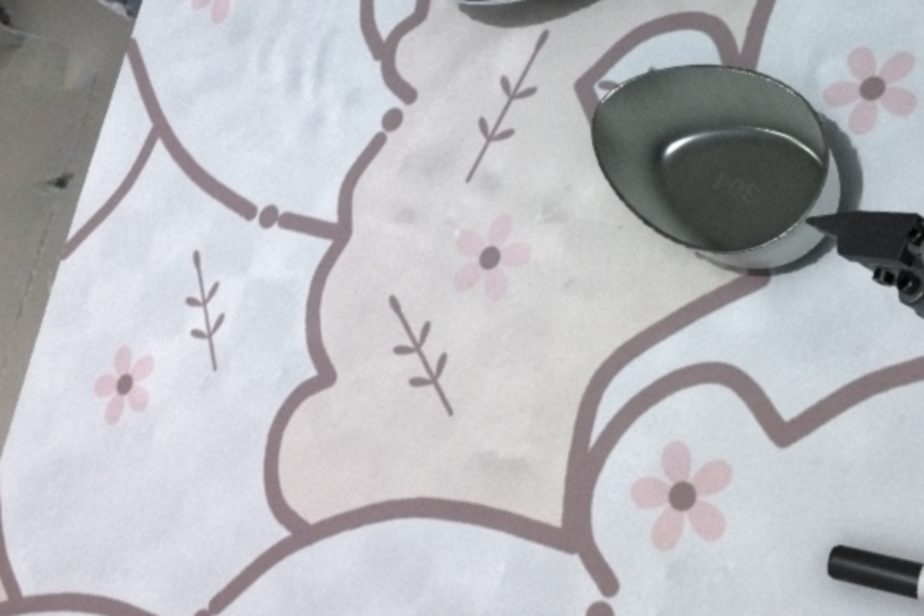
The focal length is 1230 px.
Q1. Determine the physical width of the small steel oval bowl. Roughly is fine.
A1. 0.08 m.

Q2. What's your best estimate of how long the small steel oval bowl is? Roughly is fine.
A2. 0.12 m.

